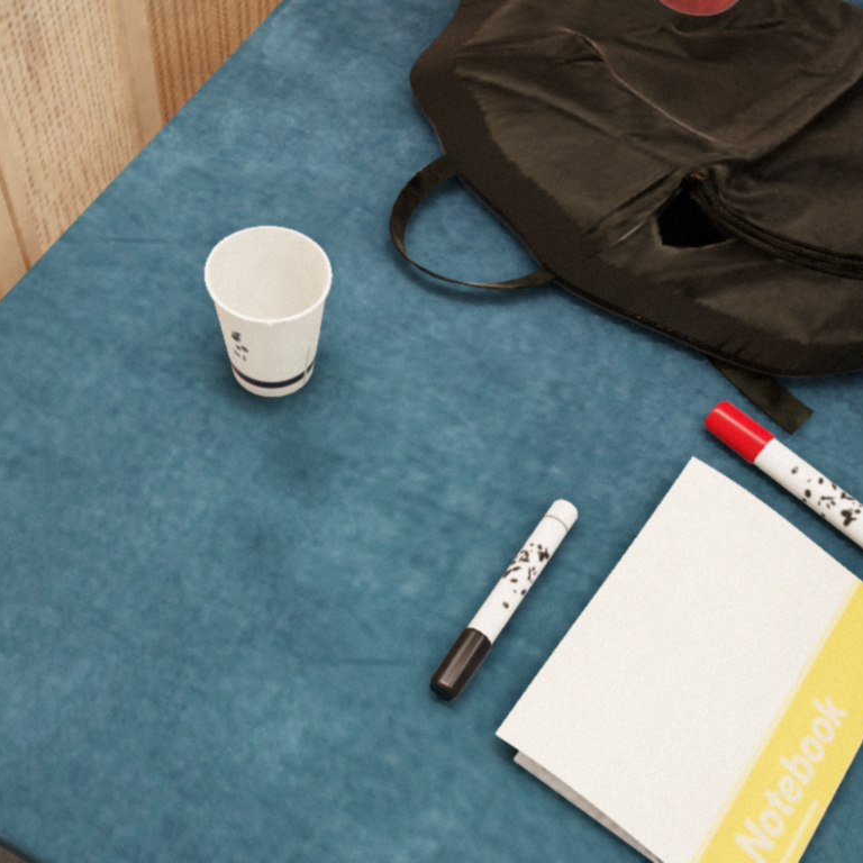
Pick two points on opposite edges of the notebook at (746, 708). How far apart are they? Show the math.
Real size ≈ 16.0 cm
Opposite edges: (592, 599), (842, 777)
Size in the image = sqrt((842 - 592)^2 + (777 - 599)^2) = 307 px
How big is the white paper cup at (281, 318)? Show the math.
Real size ≈ 10.5 cm
Opposite edges: (253, 227), (302, 385)
Size in the image = sqrt((302 - 253)^2 + (385 - 227)^2) = 165 px
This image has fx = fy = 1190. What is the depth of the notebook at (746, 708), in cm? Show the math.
Distance from the camera = focal length * real size / size in the image = 1190 * 16.0 / 307 = 62.0 cm
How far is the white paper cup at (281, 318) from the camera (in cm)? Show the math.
Distance from the camera = focal length * real size / size in the image = 1190 * 10.5 / 165 = 75.7 cm
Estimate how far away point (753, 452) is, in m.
0.730
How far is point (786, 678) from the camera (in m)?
0.656
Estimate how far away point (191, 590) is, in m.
0.678
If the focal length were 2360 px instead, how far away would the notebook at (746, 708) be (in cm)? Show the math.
Distance from the camera = focal length * real size / size in the image = 2360 * 16.0 / 307 = 123.0 cm
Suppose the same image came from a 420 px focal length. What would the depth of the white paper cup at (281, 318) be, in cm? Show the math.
Distance from the camera = focal length * real size / size in the image = 420 * 10.5 / 165 = 26.7 cm
